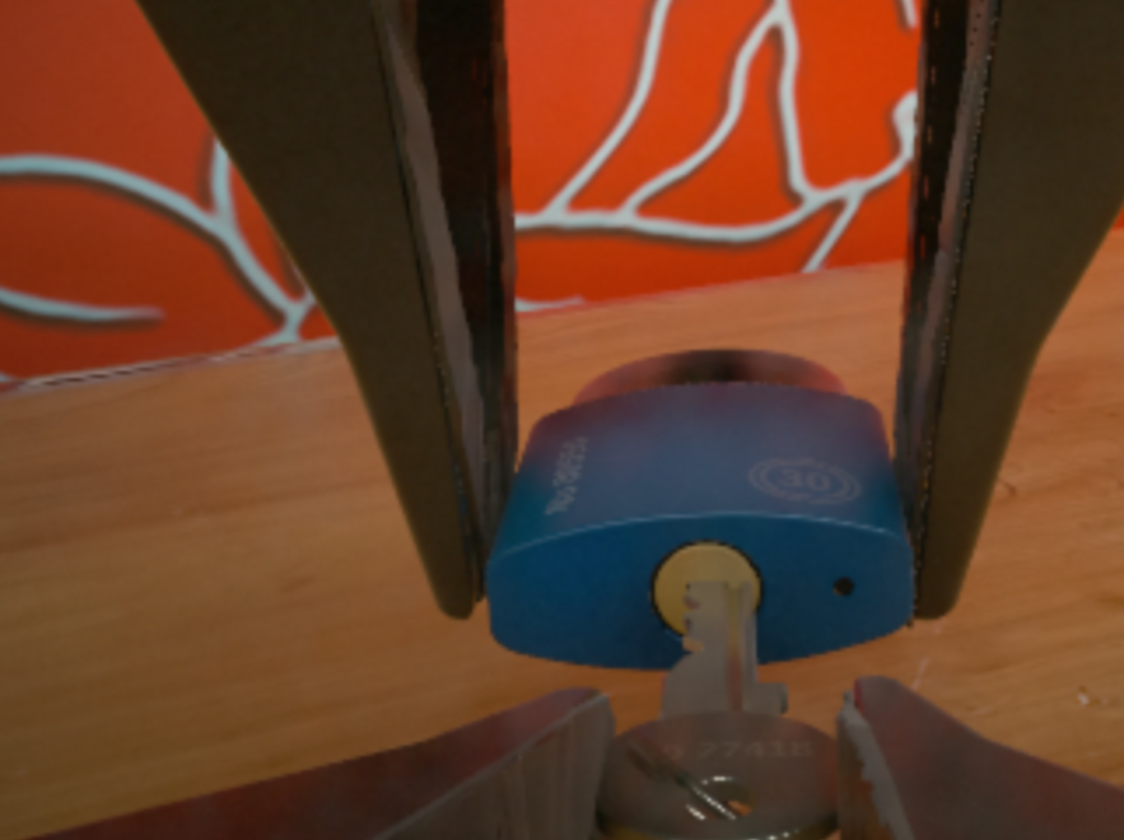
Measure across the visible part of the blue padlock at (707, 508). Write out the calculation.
True size ≈ 3.6 cm
Edge pixels: (500, 522), (899, 496)
Size in pixels = √((899 - 500)² + (522 - 496)²) = 400 px
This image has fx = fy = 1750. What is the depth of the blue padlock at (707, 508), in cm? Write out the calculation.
Depth = focal length × true size / size in pixels = 1750 × 3.6 / 400 = 15.8 cm
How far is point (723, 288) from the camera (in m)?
0.59
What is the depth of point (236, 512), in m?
0.40
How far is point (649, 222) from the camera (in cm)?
59.7
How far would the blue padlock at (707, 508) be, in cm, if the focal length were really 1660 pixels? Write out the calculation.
Depth = focal length × true size / size in pixels = 1660 × 3.6 / 400 = 14.9 cm
